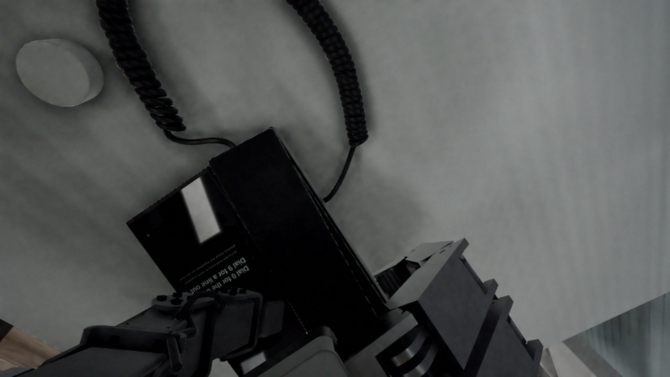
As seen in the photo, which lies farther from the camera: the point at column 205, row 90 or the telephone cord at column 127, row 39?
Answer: The point at column 205, row 90 lies farther out.
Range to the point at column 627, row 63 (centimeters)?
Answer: Depth: 24.3 cm.
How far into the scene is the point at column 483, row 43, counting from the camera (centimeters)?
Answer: 21.9 cm or so.
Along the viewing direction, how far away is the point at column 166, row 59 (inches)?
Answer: That's 7.6 in.
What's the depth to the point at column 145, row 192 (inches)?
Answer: It's 9.1 in away.
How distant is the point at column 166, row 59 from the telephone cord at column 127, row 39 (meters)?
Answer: Approximately 0.026 m.
